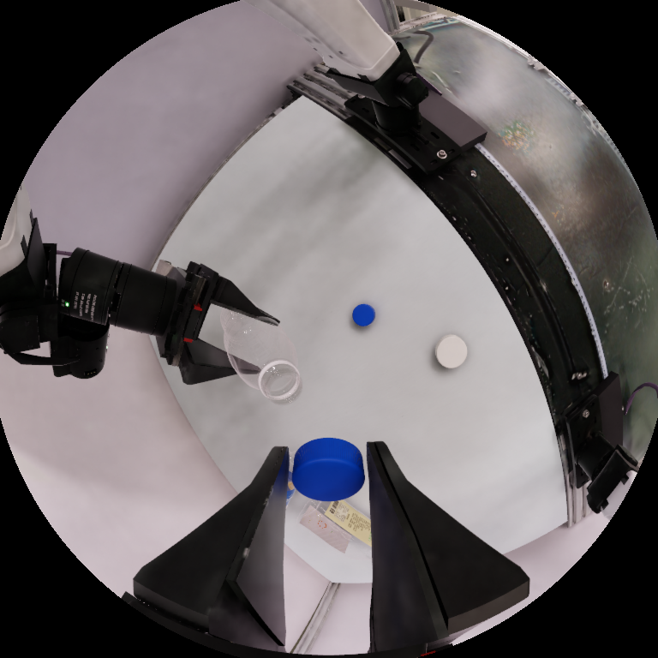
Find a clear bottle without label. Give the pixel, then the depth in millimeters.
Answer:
[260,359], 165 millimeters

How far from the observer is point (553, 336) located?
225 mm

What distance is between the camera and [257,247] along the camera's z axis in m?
0.372

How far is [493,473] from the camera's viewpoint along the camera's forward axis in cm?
27.2

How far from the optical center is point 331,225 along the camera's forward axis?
12.73 inches

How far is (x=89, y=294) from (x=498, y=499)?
0.616m

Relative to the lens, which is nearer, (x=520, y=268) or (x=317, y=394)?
(x=520, y=268)

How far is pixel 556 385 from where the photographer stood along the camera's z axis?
22.6 centimetres

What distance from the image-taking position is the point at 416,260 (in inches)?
11.36

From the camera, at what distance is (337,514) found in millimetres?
322

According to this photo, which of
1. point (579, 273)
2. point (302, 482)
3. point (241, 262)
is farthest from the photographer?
point (241, 262)

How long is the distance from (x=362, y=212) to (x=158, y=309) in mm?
283

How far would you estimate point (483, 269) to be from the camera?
25.7cm

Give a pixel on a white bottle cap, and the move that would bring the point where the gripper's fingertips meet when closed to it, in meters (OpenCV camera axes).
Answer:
(451, 354), offset (0.157, -0.033, 0.181)

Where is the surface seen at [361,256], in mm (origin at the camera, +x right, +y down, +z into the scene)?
(46, -101, 314)

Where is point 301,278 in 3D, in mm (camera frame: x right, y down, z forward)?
(-42, -78, 350)

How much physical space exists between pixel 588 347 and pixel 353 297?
390 millimetres

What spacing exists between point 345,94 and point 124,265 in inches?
17.83

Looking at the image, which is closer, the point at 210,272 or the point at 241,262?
the point at 210,272
